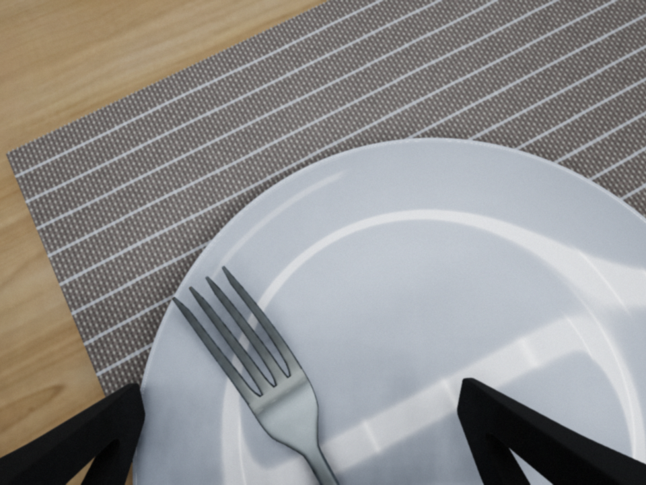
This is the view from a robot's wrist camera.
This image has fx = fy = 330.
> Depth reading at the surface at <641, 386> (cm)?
13.0
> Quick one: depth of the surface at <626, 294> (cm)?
13.2
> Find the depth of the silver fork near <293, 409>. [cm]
11.7
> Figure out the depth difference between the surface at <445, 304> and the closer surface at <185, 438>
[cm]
2.3
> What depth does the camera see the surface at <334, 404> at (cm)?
12.1
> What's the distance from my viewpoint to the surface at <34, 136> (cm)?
13.3
